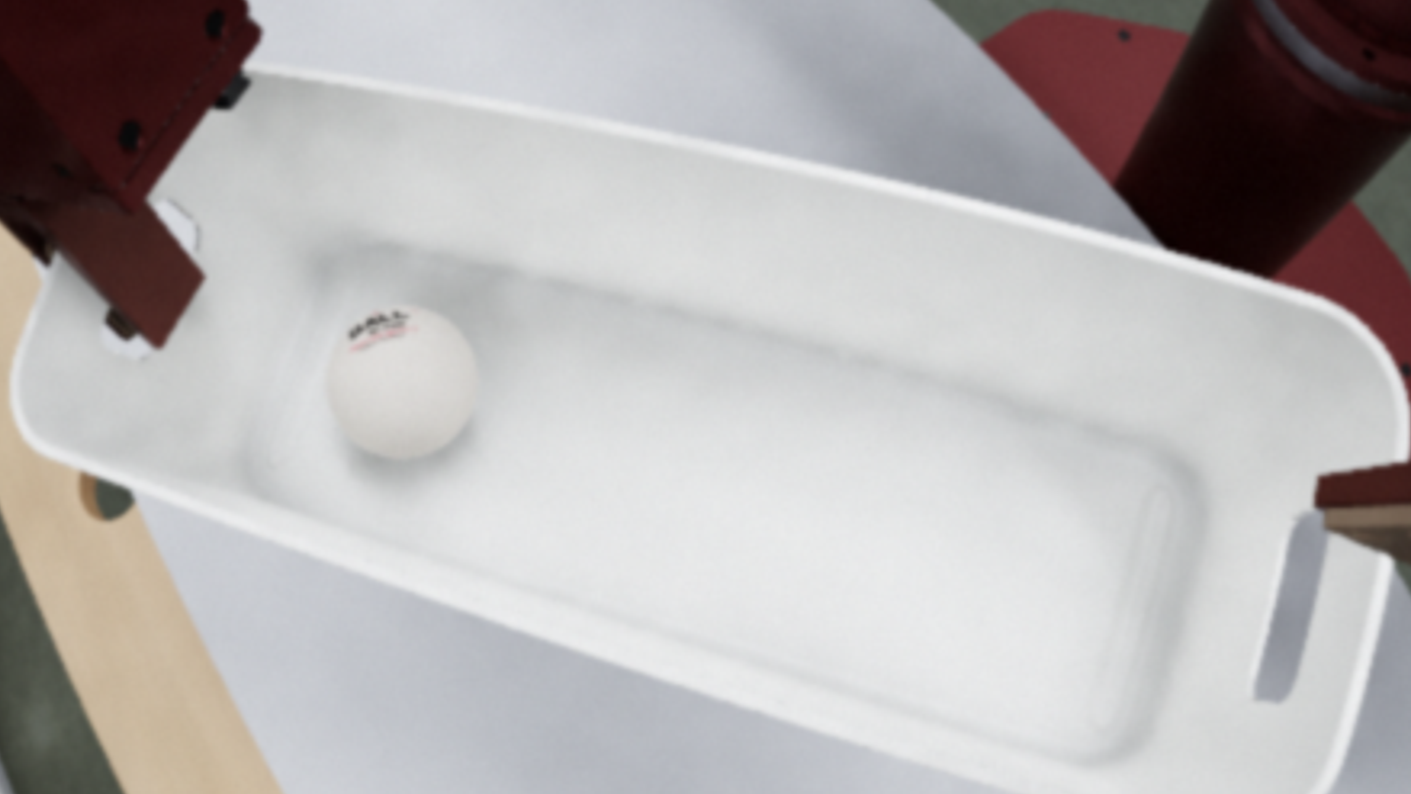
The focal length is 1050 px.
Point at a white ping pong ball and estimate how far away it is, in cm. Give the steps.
Pixel: (390, 397)
Opposite edges: (347, 328), (456, 436)
Apparent size = √((456 − 347)² + (436 − 328)²) = 153 px
Actual size ≈ 3.9 cm
Distance from the camera = focal length × actual size ÷ apparent size = 1050 × 3.9 ÷ 153 = 26.8 cm
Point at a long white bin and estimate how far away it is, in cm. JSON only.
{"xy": [924, 474], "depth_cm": 25.2}
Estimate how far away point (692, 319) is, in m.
0.276
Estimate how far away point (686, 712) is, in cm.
44.7
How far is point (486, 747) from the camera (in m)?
0.464
